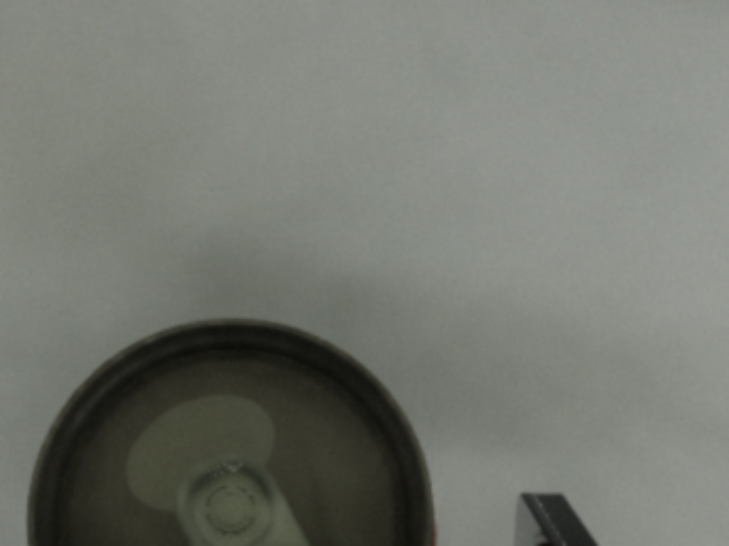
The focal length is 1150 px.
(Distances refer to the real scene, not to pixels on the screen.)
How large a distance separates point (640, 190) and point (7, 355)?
0.158 meters

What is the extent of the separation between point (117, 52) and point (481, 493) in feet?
0.473

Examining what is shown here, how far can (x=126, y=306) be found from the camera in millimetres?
269

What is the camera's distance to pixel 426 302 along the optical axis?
0.901 ft

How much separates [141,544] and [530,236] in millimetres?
158

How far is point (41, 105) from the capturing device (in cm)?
28.8

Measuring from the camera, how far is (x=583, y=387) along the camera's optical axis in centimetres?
26.9

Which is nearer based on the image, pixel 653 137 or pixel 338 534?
pixel 338 534

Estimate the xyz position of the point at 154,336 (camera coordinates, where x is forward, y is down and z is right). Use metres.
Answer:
(0.156, 0.009, -0.029)

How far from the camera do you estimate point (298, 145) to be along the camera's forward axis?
0.948 ft

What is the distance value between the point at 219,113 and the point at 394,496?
0.158 meters

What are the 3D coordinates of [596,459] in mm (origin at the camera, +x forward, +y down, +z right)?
(262, 42, 52)

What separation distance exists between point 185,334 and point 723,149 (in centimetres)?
18.3

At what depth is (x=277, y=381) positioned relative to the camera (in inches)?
6.27

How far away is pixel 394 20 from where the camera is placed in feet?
1.002

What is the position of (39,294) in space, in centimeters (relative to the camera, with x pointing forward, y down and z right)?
(26.8, 0.5, -7.7)

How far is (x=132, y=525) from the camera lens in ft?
0.489

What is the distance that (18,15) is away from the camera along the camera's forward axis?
298mm
